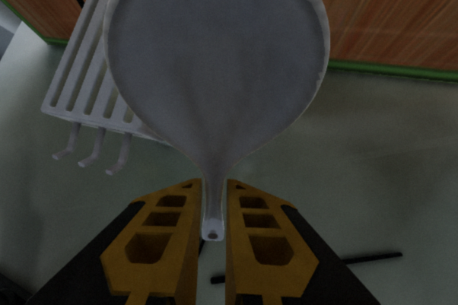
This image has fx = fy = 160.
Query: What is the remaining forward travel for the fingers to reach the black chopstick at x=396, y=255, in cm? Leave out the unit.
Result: 4.0
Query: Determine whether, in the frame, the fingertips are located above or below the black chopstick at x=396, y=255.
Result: above
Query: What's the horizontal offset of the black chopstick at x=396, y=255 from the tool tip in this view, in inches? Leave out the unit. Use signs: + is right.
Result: 8.5
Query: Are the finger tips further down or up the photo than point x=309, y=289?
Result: up
